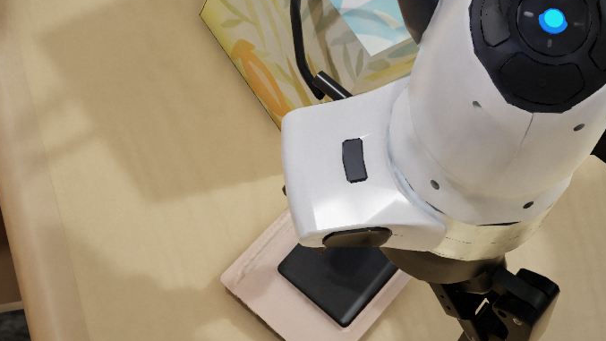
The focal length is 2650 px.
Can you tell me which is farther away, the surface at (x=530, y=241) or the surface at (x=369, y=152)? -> Out of the surface at (x=530, y=241) and the surface at (x=369, y=152), the one further from the camera is the surface at (x=530, y=241).
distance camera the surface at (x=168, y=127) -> The depth of the surface at (x=168, y=127) is 1.48 metres.
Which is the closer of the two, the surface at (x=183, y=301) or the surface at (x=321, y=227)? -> Comparing how far the surface at (x=183, y=301) and the surface at (x=321, y=227) are from the camera, the nearer is the surface at (x=321, y=227).
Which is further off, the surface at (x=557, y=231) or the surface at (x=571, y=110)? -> Of the surface at (x=557, y=231) and the surface at (x=571, y=110), the more remote from the camera is the surface at (x=557, y=231).
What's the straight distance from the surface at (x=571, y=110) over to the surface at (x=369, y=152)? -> The real-world distance between the surface at (x=571, y=110) and the surface at (x=369, y=152) is approximately 0.15 metres.
